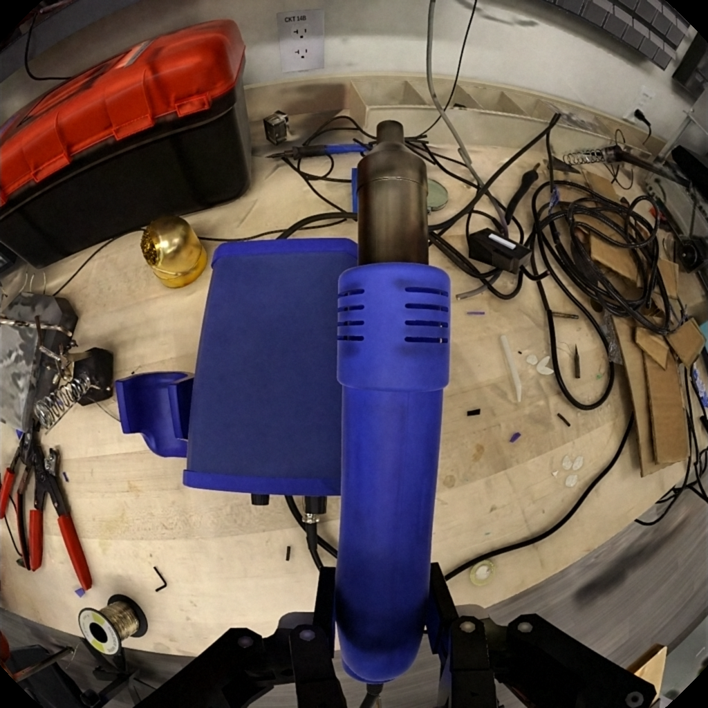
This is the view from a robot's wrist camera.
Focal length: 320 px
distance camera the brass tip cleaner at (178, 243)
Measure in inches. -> around 11.3 inches
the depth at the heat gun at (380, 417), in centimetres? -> around 9.0 centimetres
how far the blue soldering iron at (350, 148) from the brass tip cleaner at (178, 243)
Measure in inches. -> around 11.3 inches
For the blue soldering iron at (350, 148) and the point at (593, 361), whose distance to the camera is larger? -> the blue soldering iron at (350, 148)
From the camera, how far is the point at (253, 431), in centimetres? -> around 15.1 centimetres
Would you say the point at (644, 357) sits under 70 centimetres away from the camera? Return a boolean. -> true
